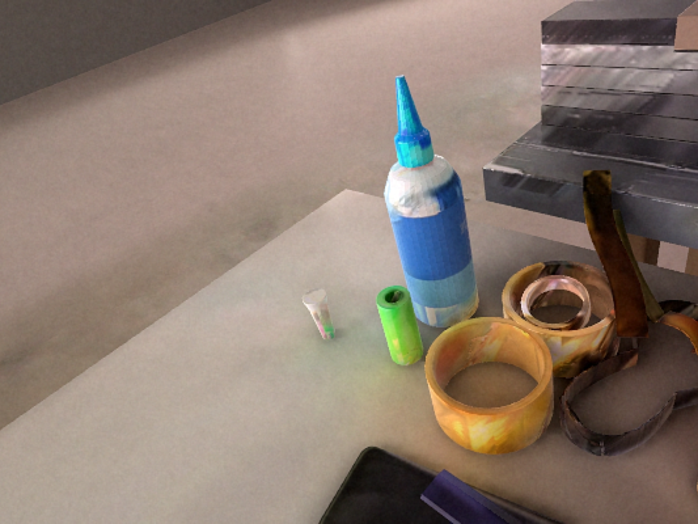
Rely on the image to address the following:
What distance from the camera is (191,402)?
0.453 m

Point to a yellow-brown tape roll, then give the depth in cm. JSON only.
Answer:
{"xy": [567, 341], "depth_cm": 35.1}

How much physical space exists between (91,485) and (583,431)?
36.6cm

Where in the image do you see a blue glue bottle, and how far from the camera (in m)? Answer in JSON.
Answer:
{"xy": [444, 246], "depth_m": 0.394}

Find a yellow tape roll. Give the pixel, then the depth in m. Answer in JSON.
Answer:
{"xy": [476, 432], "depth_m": 0.332}

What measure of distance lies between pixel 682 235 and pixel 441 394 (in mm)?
218

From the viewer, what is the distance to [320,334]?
1.578 ft

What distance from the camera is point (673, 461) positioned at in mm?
307

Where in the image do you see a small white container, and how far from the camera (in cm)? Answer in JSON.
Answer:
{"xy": [321, 318], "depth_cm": 45.3}

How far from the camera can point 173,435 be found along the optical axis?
0.428 meters

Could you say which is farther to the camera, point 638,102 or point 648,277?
point 648,277

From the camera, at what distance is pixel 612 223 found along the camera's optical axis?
0.375 meters

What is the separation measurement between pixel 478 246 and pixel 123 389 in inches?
14.64

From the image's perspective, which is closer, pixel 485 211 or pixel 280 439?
pixel 280 439

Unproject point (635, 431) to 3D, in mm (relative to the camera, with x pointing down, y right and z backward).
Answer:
(105, 177, -307)

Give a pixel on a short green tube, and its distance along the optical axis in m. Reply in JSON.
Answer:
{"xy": [404, 343], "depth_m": 0.408}

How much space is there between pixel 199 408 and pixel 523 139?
38.9 centimetres

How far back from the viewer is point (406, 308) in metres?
0.391

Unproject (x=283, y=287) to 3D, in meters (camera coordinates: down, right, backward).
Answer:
(0.027, -0.070, -0.555)

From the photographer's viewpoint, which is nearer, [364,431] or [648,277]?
[364,431]

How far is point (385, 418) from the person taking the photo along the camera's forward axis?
1.271 ft

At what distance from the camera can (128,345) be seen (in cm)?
54.2
